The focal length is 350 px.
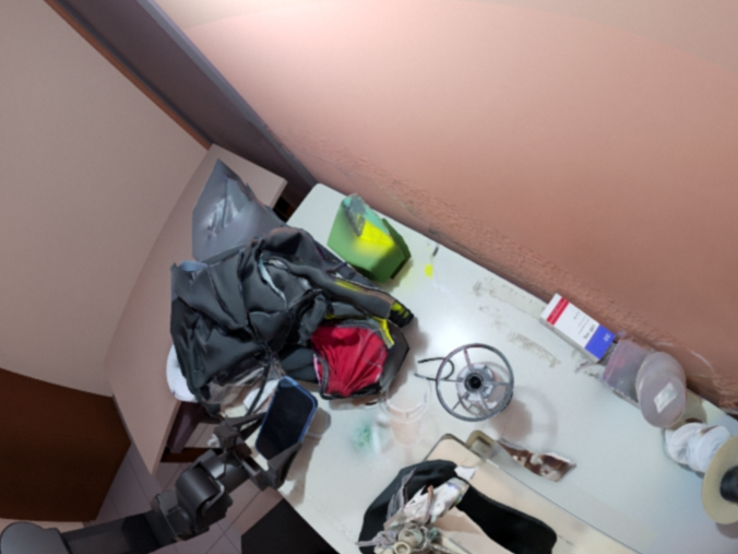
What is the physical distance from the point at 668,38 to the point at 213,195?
0.794 metres

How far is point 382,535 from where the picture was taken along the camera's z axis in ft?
0.910

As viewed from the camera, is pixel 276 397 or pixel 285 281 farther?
pixel 276 397

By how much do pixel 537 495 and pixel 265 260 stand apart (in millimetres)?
528

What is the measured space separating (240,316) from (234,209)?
0.852ft

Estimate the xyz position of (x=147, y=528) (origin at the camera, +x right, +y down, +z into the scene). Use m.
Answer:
(-0.463, 0.526, 0.509)

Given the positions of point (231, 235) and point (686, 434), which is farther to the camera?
point (231, 235)

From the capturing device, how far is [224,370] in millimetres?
545

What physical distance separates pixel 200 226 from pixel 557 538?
866 millimetres

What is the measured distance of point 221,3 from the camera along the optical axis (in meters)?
0.303

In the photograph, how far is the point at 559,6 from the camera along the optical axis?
0.125 m

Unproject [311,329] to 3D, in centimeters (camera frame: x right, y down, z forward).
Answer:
(-8.2, 7.5, 49.9)

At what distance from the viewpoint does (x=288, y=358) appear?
567mm

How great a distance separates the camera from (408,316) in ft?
1.823

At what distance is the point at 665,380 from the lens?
30.0 centimetres

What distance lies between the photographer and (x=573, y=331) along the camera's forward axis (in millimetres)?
444

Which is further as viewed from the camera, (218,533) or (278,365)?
(218,533)

